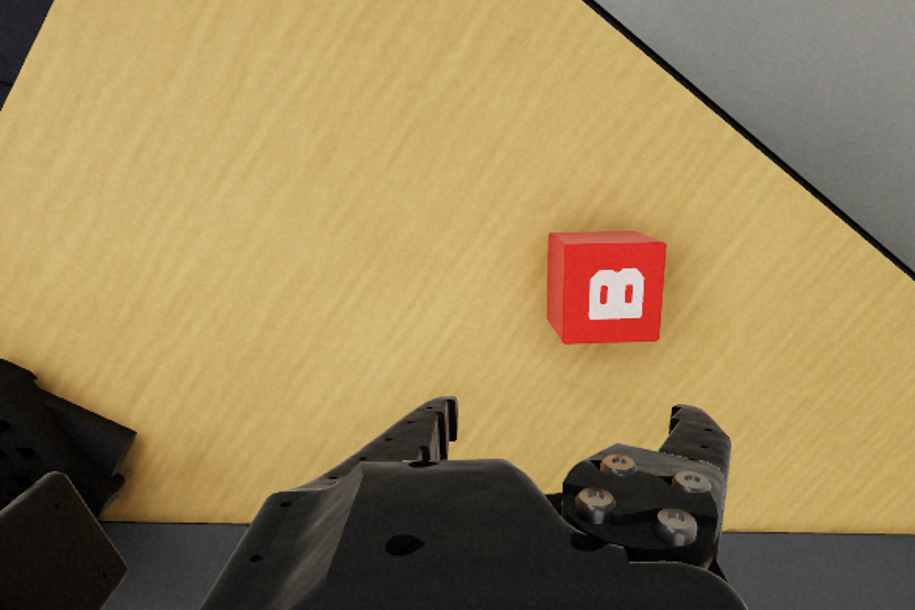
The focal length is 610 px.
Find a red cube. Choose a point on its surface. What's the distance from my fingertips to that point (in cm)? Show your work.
Where the fingertips would meet: pixel (509, 405), depth ≈ 16.4 cm
Red cube: pixel (580, 292), depth ≈ 17.7 cm
Ahead = object depth - fingertip depth = 17.7 - 16.4 = 1.3 cm
Right of the fingertips ≈ 2.1 cm
Down from the fingertips ≈ -3.1 cm
Total distance = sqrt(ahead^2 + right^2 + down^2) = sqrt(1.3^2 + 2.1^2 + (-3.1)^2) = 4.0 cm
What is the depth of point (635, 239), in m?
0.181
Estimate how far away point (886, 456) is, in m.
0.237
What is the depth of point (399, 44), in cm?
18.1
